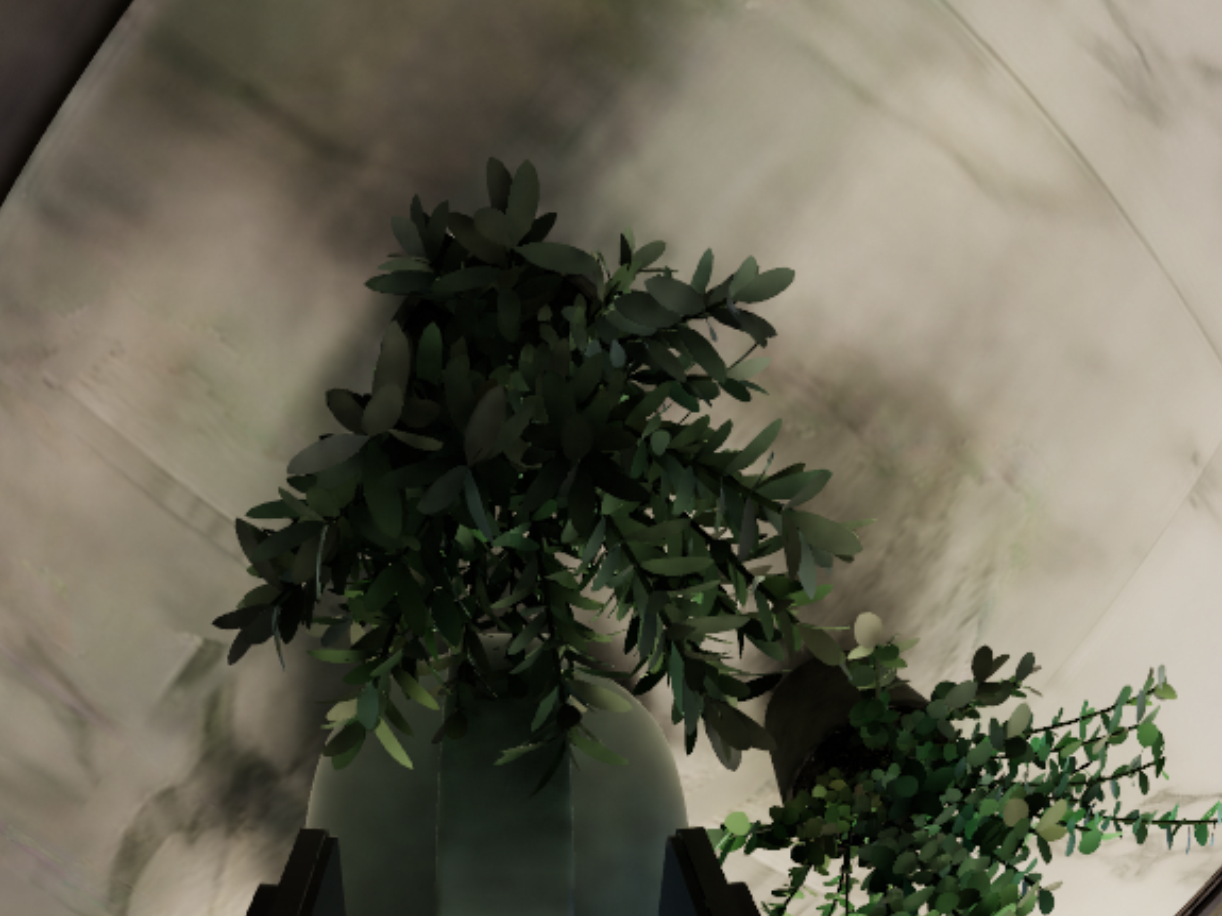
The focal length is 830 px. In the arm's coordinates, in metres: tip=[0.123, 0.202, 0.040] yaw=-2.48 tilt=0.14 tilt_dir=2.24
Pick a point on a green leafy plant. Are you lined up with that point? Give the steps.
Green leafy plant: pixel (842, 789)
Going straight down, the gripper lands at: (499, 687)
Error right in the picture ≈ 0.111 m
Error up in the picture ≈ -0.042 m
Picture right, in the arm's axes = (cos(yaw), sin(yaw)) = (cos(-2.48), sin(-2.48)) = (-0.789, -0.614)
Picture up, in the arm's axes = (-sin(yaw), cos(yaw)) = (0.614, -0.789)
Move = error right × picture right + error up × picture up = 0.111 × (-0.789, -0.614) + (-0.042) × (0.614, -0.789) = (-0.113, -0.035) m
New position = tip + move = (0.123, 0.202) + (-0.113, -0.035) = (0.010, 0.167) m
Length of the move = √((-0.113)² + (-0.035)²) = 0.118 m
Lined up (within 0.02 m)? 0.118 ≥ 0.02, so no
